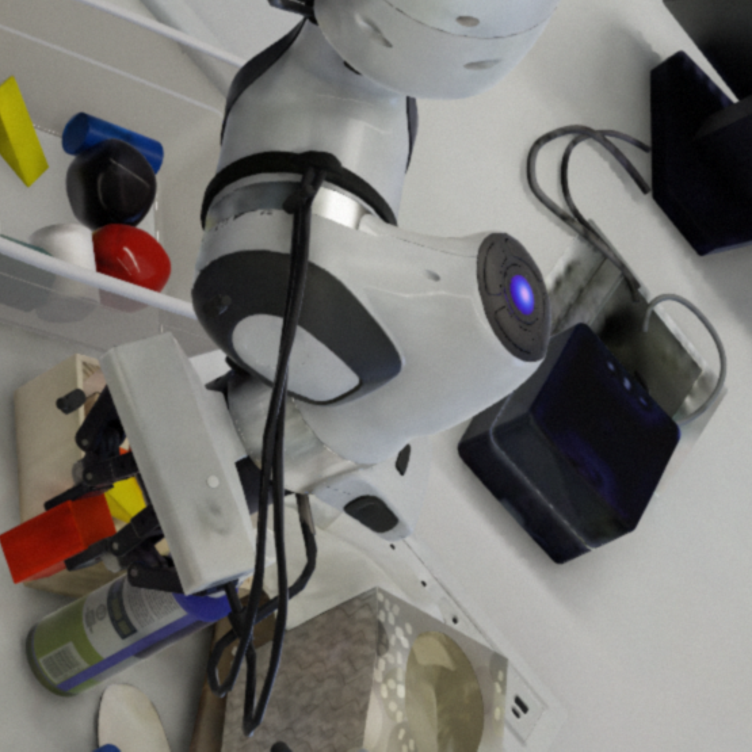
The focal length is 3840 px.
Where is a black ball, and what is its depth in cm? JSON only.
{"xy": [117, 195], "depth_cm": 245.9}
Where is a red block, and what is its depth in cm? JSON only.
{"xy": [53, 546], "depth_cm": 213.2}
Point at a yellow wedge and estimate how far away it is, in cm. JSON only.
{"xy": [21, 144], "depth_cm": 245.1}
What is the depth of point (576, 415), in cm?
266.9
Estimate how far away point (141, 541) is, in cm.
210.1
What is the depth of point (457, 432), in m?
2.67
